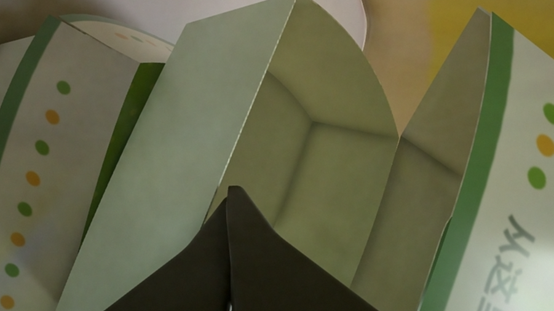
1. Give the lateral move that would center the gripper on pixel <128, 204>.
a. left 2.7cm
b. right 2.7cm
a.
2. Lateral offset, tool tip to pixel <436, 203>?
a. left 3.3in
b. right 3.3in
b.
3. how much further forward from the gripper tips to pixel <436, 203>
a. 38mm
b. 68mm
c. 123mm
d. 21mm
b.
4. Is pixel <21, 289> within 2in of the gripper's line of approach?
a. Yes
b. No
b.
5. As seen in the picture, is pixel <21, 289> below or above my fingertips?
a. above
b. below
b.
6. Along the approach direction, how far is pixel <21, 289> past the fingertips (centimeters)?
1.2cm
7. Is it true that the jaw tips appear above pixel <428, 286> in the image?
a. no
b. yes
b.
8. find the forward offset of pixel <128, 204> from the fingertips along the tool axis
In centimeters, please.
1.0cm
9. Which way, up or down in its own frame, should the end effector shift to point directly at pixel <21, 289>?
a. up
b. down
b.
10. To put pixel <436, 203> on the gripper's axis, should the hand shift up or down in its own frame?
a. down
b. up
a.
